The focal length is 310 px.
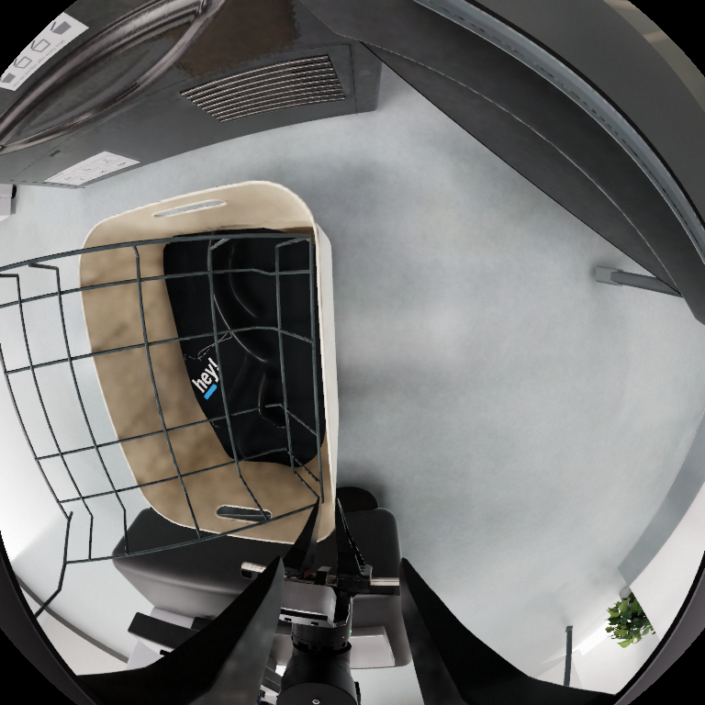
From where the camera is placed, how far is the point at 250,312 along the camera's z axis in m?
0.36

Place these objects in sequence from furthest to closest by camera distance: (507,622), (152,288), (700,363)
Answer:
(507,622)
(700,363)
(152,288)

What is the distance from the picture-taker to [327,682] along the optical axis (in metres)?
0.13

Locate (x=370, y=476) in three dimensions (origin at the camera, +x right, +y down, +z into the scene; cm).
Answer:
(3.4, 23.7, 55.4)

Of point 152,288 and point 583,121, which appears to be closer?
point 583,121

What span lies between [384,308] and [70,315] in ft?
2.19

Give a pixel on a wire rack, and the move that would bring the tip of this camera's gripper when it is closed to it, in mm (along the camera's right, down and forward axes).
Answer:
[32,263], offset (-234, -142, 43)

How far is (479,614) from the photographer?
77.5 cm

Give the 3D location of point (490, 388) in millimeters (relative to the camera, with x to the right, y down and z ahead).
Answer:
(237, 62, 491)

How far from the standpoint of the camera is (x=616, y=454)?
540 mm

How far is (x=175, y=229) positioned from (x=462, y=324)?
0.43 meters

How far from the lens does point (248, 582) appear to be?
1.145 ft

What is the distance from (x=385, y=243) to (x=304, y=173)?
0.525 ft

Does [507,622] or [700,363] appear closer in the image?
[700,363]

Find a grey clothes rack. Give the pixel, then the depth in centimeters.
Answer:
(613, 273), 36.8 centimeters

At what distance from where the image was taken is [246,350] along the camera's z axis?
37.5 cm

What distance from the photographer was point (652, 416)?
0.51 meters

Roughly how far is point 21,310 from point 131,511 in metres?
0.76

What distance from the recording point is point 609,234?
0.641 ft
